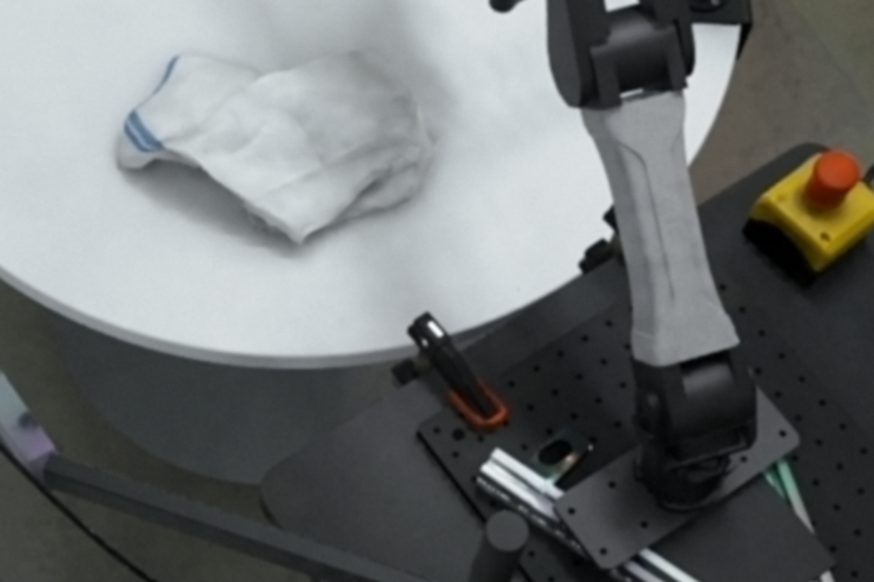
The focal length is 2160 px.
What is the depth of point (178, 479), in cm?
266.5
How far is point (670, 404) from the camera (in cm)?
158.3
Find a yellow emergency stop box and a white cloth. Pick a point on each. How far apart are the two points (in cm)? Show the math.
Yellow emergency stop box: at (804, 251), depth ≈ 179.8 cm
White cloth: at (315, 143), depth ≈ 200.6 cm
Offset across the image ≈ 40.6 cm
Depth offset = 200.6 − 179.8 = 20.8 cm
Straight-line distance = √(offset across the image² + depth offset²) = √(40.6² + 20.8²) = 45.6 cm
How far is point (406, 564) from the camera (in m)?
1.718
